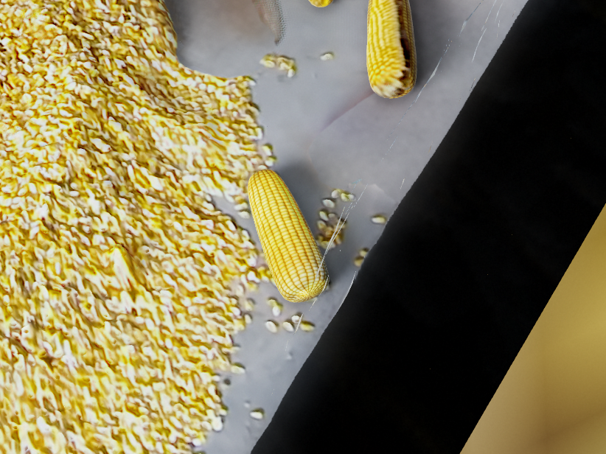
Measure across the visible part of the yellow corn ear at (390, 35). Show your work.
True span: about 5.4 cm
Endpoints: (367, 35), (414, 35)
Span in pixels = 414 - 367 = 47 px
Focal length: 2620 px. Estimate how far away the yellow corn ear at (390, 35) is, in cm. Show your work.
Depth = focal length * true span / span in pixels = 2620 * 5.4 / 47 = 301.0 cm
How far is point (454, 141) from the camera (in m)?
2.987
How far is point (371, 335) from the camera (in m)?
2.852
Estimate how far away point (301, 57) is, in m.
3.022
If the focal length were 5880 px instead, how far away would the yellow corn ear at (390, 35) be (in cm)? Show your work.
Depth = focal length * true span / span in pixels = 5880 * 5.4 / 47 = 675.6 cm
